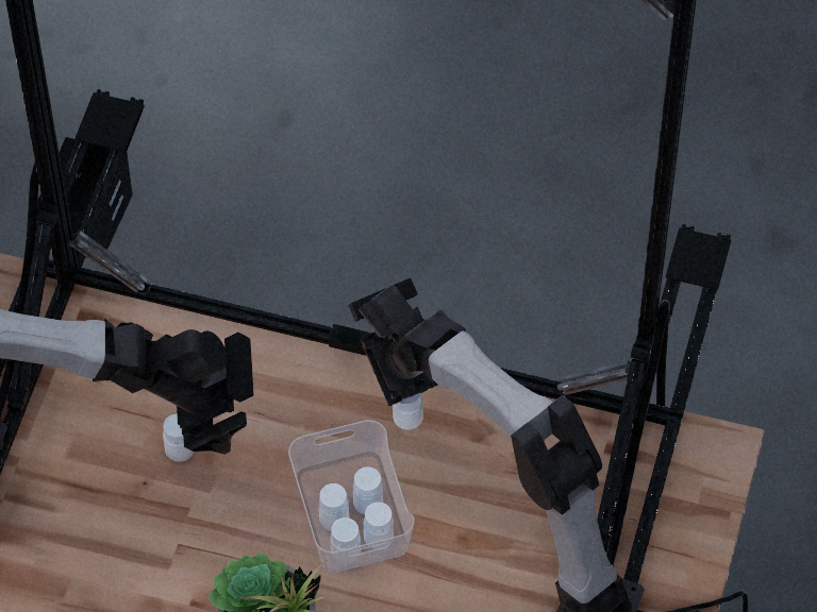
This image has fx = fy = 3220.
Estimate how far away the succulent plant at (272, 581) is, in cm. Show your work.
Physical span ≈ 14.3 cm
Endpoints: (214, 581), (320, 581)
Span in pixels = 320 - 214 = 106 px
Distance from the camera = focal length · physical span / span in pixels = 3220 · 14.3 / 106 = 434.4 cm
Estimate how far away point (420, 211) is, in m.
5.722
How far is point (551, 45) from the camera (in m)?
5.909
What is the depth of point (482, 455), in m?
4.619
